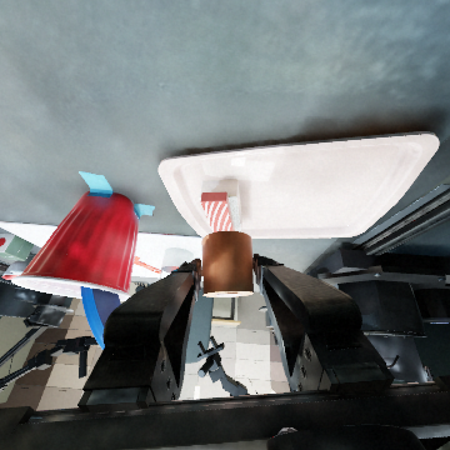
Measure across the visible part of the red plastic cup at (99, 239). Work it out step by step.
True size ≈ 13.7 cm
Opposite edges: (65, 296), (126, 196)
Apparent size = √((126 - 65)² + (296 - 196)²) = 117 px
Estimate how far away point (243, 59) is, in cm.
11.0
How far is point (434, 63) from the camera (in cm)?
10.6
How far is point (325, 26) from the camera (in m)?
0.10
